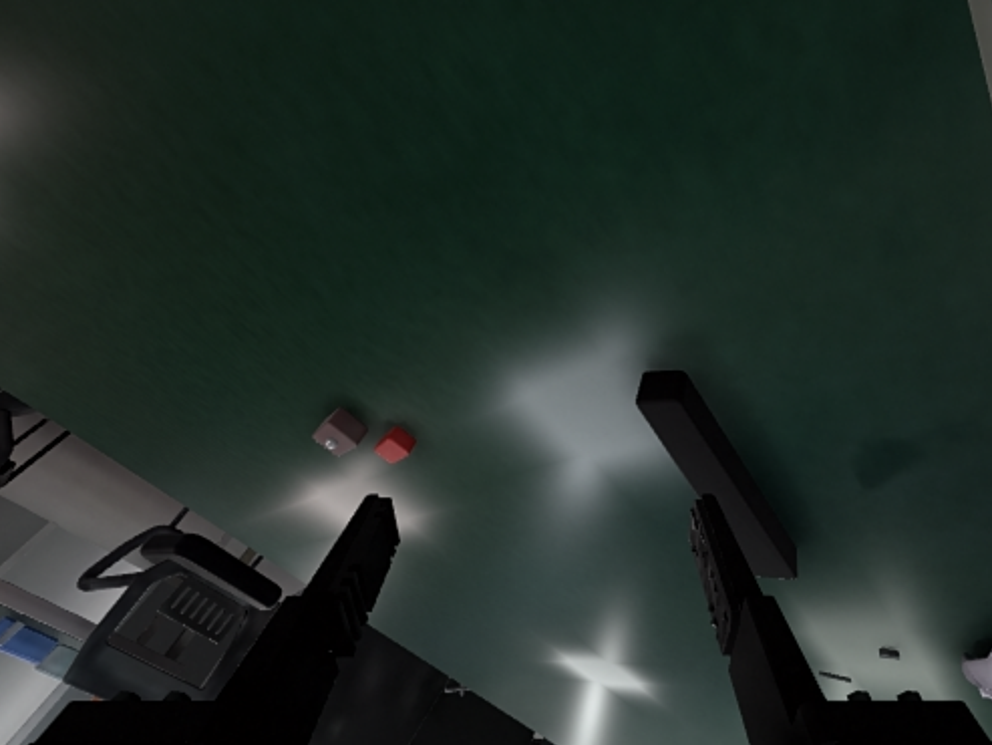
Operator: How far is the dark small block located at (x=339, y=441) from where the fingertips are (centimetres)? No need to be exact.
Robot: ~18 centimetres
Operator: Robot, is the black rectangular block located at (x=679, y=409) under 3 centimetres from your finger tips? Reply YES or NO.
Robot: NO
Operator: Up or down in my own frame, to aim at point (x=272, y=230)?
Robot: Up
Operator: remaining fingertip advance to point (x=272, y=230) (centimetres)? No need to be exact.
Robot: ~10 centimetres
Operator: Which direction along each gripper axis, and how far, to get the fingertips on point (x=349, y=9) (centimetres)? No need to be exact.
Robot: Left by 5 centimetres, up by 13 centimetres and forward by 7 centimetres
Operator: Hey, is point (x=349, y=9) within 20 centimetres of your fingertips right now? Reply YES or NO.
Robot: YES
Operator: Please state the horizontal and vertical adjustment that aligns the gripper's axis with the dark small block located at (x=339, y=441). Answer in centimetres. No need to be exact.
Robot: Left by 12 centimetres and down by 6 centimetres
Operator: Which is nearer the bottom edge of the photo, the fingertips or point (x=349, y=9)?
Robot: The fingertips
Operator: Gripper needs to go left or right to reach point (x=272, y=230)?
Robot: Left
